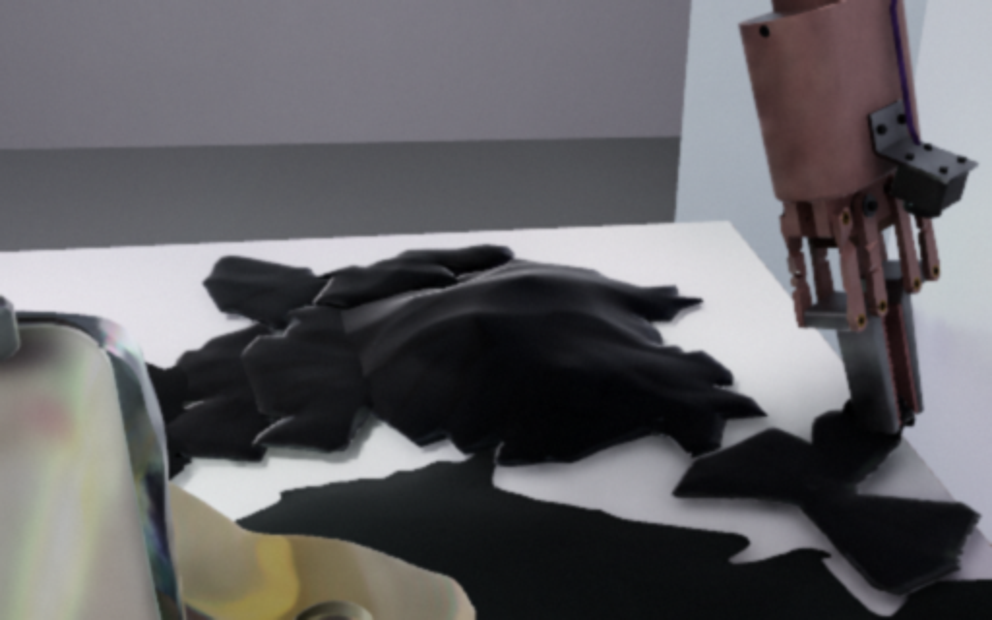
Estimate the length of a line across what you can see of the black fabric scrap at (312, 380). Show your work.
True size ≈ 5.8 cm
Opposite edges: (252, 389), (362, 374)
Size in the image = √((362 - 252)² + (389 - 374)²) = 111 px
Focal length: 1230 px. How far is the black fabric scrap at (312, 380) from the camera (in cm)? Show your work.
Distance from the camera = focal length · true size / size in the image = 1230 · 5.8 / 111 = 64.3 cm
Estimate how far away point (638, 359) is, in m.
0.65
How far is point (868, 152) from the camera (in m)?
0.54
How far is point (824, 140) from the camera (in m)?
0.52
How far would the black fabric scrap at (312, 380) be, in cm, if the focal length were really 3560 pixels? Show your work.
Distance from the camera = focal length · true size / size in the image = 3560 · 5.8 / 111 = 186.0 cm
